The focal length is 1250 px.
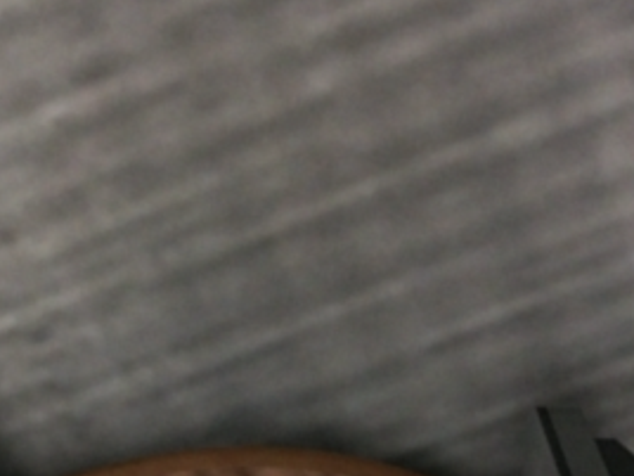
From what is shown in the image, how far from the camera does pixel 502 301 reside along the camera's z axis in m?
0.185

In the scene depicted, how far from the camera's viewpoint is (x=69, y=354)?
186mm

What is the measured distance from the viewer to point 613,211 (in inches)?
7.07

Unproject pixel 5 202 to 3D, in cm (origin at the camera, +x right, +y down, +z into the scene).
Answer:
(-4.4, -0.5, 17.7)

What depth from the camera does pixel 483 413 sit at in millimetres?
192

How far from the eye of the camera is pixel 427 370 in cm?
18.9

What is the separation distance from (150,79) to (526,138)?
53mm

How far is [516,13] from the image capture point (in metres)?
0.168

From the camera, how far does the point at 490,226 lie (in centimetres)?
18.0

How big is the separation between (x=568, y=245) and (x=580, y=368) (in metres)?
0.020

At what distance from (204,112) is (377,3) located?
0.091 feet

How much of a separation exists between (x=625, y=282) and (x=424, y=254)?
0.030 m

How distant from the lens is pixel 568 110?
0.173 metres

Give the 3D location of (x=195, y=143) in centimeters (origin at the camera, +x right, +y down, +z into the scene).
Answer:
(-1.7, -1.3, 17.4)

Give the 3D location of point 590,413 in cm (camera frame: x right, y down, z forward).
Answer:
(4.2, 2.7, 19.2)

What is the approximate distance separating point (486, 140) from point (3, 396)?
0.082m

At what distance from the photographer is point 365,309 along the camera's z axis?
18.5 cm

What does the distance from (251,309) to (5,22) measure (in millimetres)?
53
